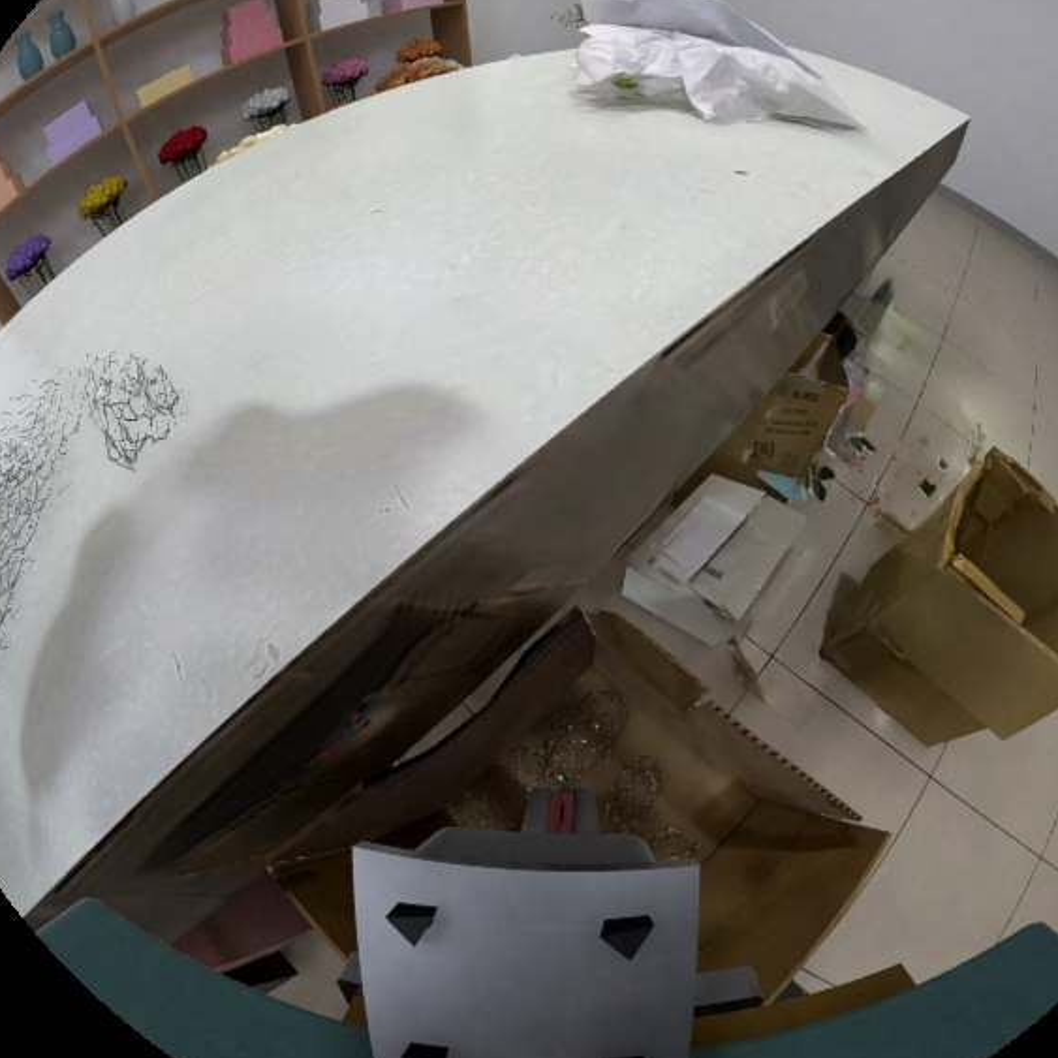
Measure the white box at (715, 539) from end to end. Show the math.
True size ≈ 31.8 cm
Edges: (663, 618), (751, 487)
Size in the image = √((751 - 663)² + (618 - 487)²) = 158 px
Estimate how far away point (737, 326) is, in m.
0.26
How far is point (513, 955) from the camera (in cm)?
2.4
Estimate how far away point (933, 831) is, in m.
0.67
